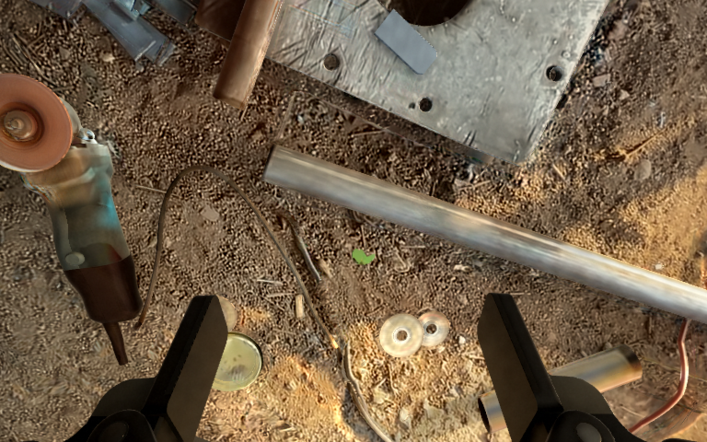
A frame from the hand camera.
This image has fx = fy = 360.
distance from camera to the angle grinder near (36, 149)?
(A) 19.9 inches
(B) 13.9 inches
(C) 9.7 inches
(D) 6.8 inches
B
distance from camera to the long silver steel pipe near (420, 212)?
(A) 16.7 inches
(B) 7.9 inches
A
distance from camera to the brown grinder cord near (303, 288)?
(A) 17.9 inches
(B) 3.8 inches
(C) 8.2 inches
(D) 39.1 inches
A
distance from camera to the hammer near (244, 70)?
(A) 7.9 inches
(B) 22.9 inches
(C) 13.4 inches
C
distance from camera to the point at (596, 403)?
(A) 3.4 inches
(B) 11.7 inches
(C) 5.2 inches
(D) 7.8 inches
A
